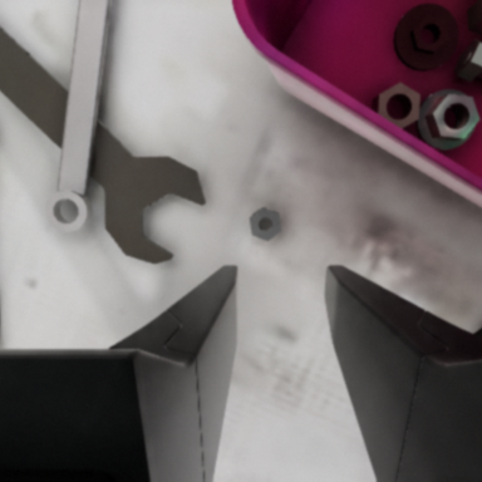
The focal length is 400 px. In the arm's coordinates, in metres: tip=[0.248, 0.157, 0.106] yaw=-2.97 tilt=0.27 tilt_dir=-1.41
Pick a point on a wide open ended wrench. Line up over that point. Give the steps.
Wide open ended wrench: at (16, 65)
Going straight down, the gripper lands at: (271, 254)
Gap right in the picture ≈ -0.096 m
Gap up in the picture ≈ 0.072 m
Picture right, in the arm's axes = (cos(yaw), sin(yaw)) = (cos(-2.97), sin(-2.97)) = (-0.985, -0.171)
Picture up, in the arm's axes = (-sin(yaw), cos(yaw)) = (0.171, -0.985)
Move = gap right × picture right + gap up × picture up = -0.096 × (-0.985, -0.171) + 0.072 × (0.171, -0.985) = (0.107, -0.055) m
Target = tip + move = (0.248, 0.157) + (0.107, -0.055) = (0.355, 0.102) m
Distance to move = √(0.107² + (-0.055)²) = 0.120 m
Lined up to begin with (within 0.02 m)? 0.120 ≥ 0.02, so no
